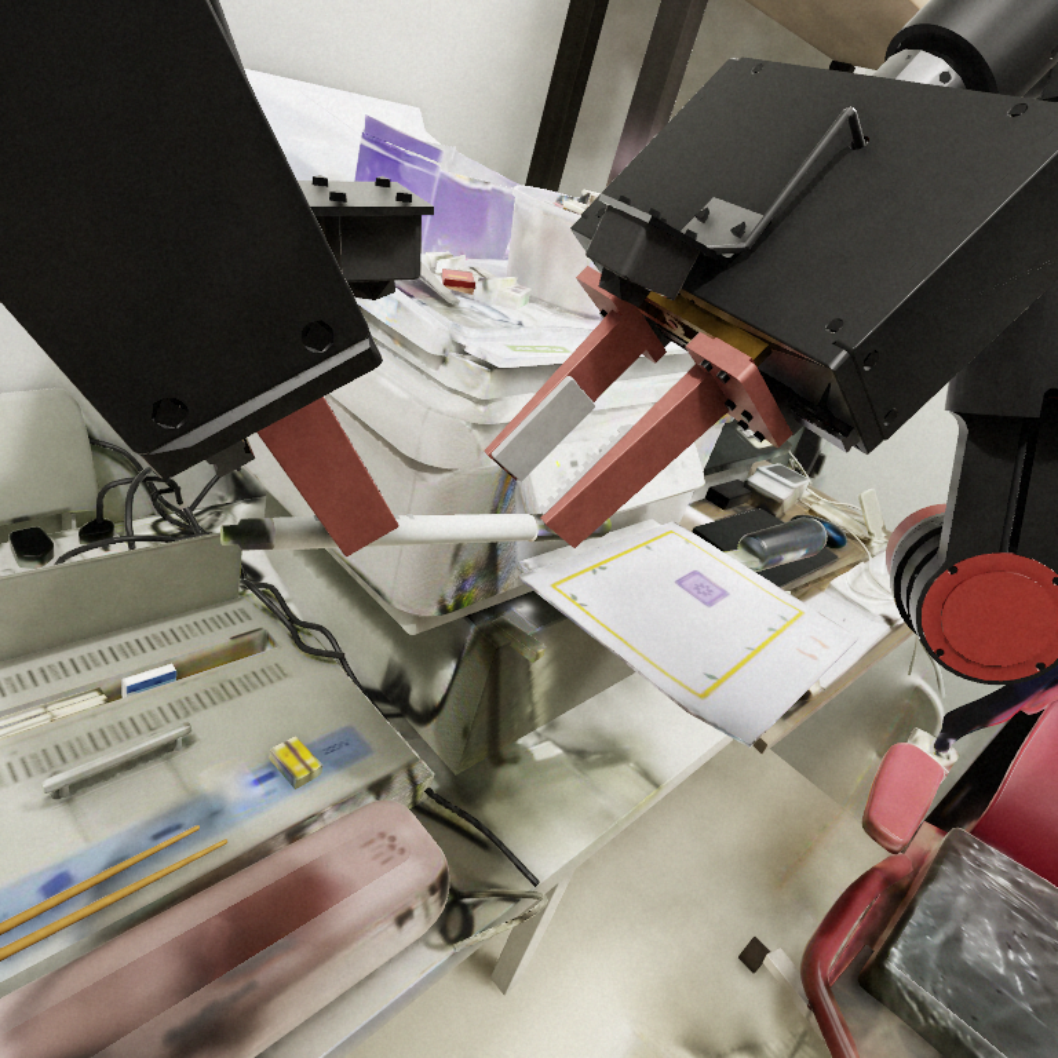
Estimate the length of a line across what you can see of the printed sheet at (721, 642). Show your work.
Real span ≈ 19.6 cm
Endpoints: (580, 553), (803, 694)
Span in the image = √((803 − 580)² + (694 − 553)²) = 264 px
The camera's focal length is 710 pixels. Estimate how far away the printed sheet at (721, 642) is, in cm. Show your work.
Depth = focal length × real span ÷ span in the image = 710 × 19.6 ÷ 264 = 52.7 cm
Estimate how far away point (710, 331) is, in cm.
21.8
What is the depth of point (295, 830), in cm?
49.2
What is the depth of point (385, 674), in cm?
67.6
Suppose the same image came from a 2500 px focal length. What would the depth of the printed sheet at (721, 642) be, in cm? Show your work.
Depth = focal length × real span ÷ span in the image = 2500 × 19.6 ÷ 264 = 185.6 cm
